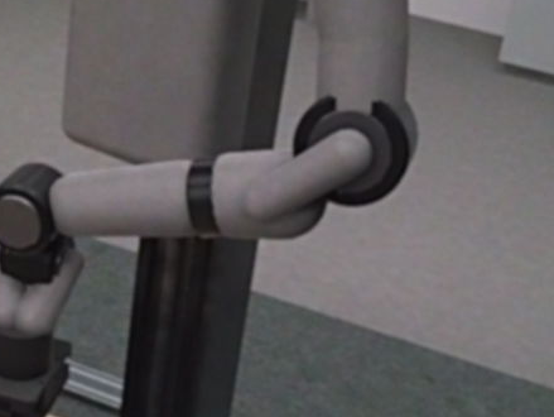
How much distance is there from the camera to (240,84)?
1133mm

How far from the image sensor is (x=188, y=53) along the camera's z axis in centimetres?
108.0

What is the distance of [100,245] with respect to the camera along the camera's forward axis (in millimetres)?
2795

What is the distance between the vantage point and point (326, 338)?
258.7 centimetres

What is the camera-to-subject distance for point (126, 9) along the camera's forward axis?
1.097 m

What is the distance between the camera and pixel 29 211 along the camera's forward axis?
0.981 m

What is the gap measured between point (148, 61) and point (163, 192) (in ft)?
0.635

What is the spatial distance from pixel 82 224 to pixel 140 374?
18.39 inches

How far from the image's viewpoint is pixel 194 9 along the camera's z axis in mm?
1062

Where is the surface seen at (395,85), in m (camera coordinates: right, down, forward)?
(0.087, -0.090, 0.903)

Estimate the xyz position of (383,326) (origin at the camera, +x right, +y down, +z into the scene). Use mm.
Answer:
(230, 257, 2675)

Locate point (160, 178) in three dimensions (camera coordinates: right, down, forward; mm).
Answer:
(-92, -23, 961)

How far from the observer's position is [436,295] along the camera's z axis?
9.315 feet

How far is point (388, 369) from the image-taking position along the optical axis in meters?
2.514
